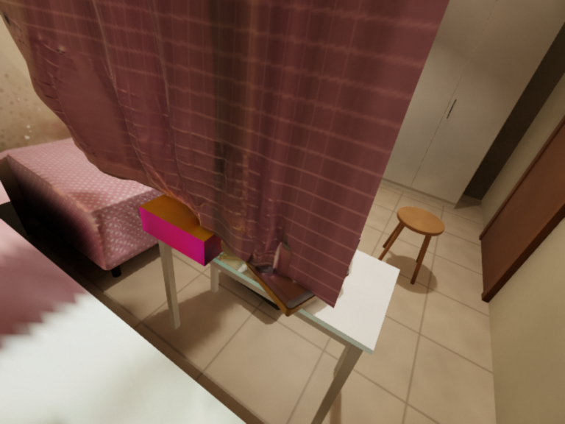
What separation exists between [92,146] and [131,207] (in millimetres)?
437

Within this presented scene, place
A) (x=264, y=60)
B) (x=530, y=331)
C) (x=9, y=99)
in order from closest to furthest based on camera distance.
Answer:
(x=264, y=60)
(x=530, y=331)
(x=9, y=99)

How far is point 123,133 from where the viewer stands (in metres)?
1.028

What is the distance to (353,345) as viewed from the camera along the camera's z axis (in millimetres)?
813

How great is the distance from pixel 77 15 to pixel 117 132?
0.358 meters

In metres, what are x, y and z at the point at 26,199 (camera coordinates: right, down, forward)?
(-1.580, -0.080, 1.703)

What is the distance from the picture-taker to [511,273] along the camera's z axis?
1810 millimetres

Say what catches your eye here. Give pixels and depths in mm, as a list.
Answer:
- shallow storage box [285, 311]: 784 mm

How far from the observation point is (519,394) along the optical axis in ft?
4.150

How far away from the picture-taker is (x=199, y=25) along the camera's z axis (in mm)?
604

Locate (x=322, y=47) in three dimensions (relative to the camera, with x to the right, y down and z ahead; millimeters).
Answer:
(73, -301, 505)

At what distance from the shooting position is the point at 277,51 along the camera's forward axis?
54.5 centimetres

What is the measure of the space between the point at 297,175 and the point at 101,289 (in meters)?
1.569

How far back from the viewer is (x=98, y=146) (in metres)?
1.075

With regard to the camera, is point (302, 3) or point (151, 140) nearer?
point (302, 3)

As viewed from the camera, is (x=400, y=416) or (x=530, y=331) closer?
(x=400, y=416)

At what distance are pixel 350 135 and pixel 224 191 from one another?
1.275 feet

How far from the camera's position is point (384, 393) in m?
1.373
